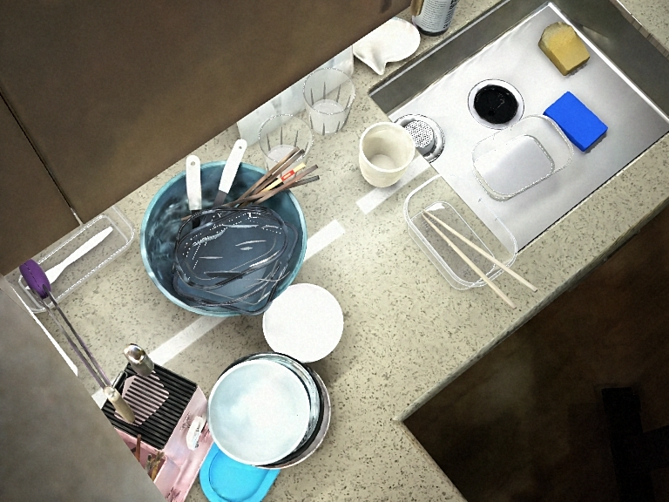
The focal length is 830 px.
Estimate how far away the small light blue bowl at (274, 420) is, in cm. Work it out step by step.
True span ≈ 14.9 cm
Opposite edges: (221, 449), (295, 375)
Apparent span = √((295 - 221)² + (449 - 375)²) = 105 px
Distance from the camera = focal length · true span / apparent span = 830 · 14.9 / 105 = 117.8 cm
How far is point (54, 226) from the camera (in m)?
0.739
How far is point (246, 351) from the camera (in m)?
1.336
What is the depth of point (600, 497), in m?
2.138
